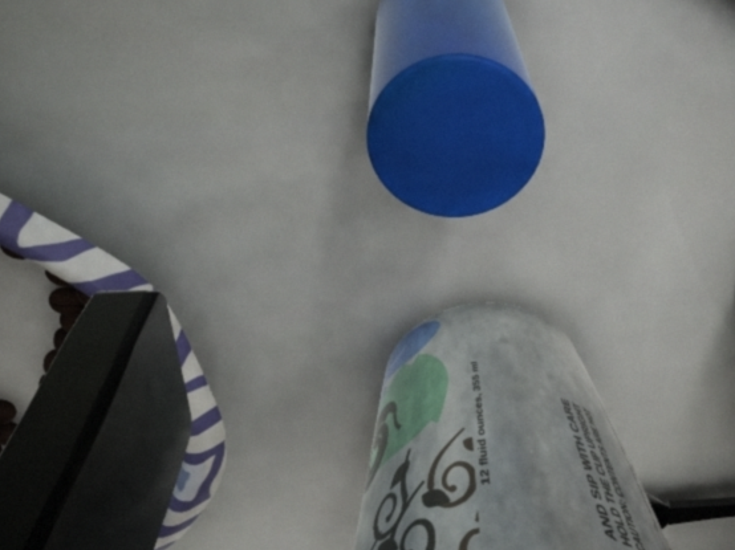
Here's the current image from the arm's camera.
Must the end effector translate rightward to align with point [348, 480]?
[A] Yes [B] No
B
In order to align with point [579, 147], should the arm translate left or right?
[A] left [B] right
B
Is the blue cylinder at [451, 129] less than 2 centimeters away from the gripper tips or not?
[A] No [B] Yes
A
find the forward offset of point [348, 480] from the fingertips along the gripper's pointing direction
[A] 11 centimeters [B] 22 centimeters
A
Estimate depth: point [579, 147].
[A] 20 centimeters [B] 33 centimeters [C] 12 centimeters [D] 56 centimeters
A
